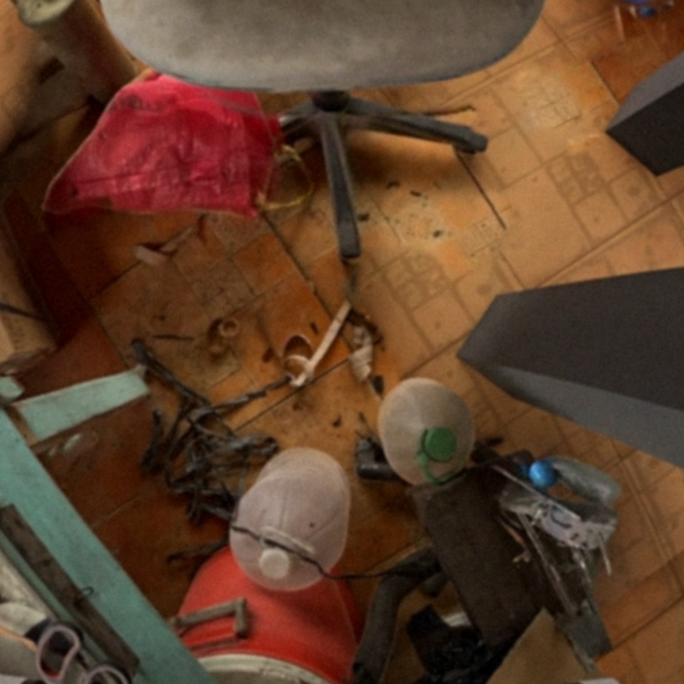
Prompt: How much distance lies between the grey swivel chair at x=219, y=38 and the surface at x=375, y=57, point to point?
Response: Around 12.7 cm

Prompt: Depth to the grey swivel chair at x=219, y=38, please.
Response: Around 47.0 cm

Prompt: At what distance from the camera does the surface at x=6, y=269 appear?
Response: Around 103.1 cm

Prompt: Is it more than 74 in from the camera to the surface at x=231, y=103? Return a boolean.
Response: False

